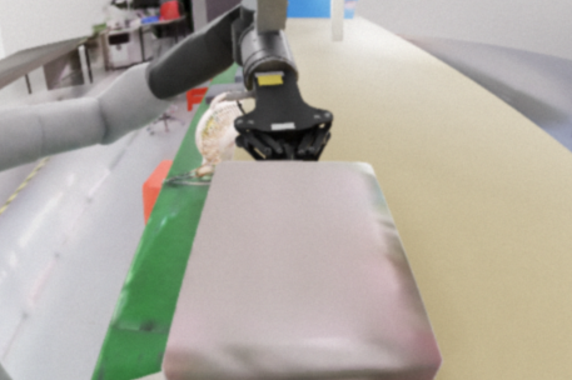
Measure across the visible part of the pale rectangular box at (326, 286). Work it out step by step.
Actual size ≈ 11.9 cm
Edge pixels: (181, 286), (417, 286)
Apparent size = 417 - 181 = 236 px
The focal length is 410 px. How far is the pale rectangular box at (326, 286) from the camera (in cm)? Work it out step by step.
Distance from the camera = focal length · actual size / apparent size = 410 · 11.9 / 236 = 20.7 cm
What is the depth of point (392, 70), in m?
0.816
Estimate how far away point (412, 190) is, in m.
0.395
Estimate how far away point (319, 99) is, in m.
0.630
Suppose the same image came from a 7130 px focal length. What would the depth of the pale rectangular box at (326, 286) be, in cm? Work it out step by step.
Distance from the camera = focal length · actual size / apparent size = 7130 · 11.9 / 236 = 359.5 cm
